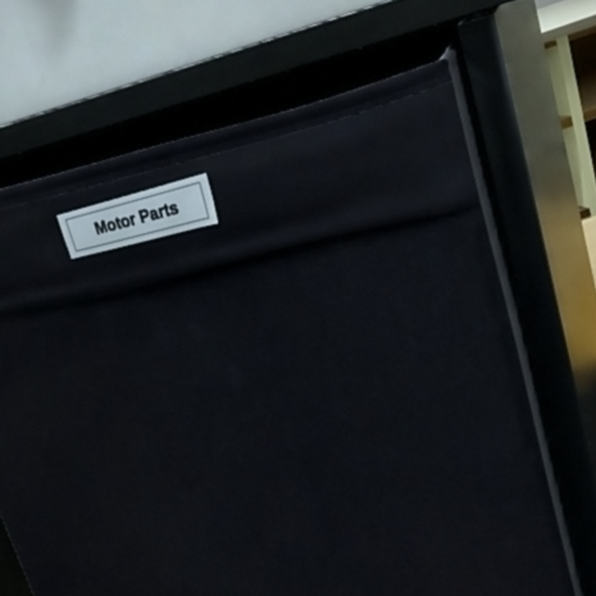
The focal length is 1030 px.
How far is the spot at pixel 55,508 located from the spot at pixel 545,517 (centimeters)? Approximately 27.4 centimetres.
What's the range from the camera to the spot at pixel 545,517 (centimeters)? Approximately 52.1 centimetres.
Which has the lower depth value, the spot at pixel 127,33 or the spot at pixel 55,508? The spot at pixel 127,33.
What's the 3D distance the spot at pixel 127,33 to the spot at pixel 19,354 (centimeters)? Approximately 18.4 centimetres.
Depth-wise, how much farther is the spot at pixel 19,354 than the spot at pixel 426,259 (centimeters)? Approximately 7.4 centimetres.
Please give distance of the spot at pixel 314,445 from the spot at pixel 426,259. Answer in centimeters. Approximately 11.6 centimetres.
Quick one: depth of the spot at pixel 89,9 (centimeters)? Approximately 51.2 centimetres.
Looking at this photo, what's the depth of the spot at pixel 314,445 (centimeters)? Approximately 53.2 centimetres.
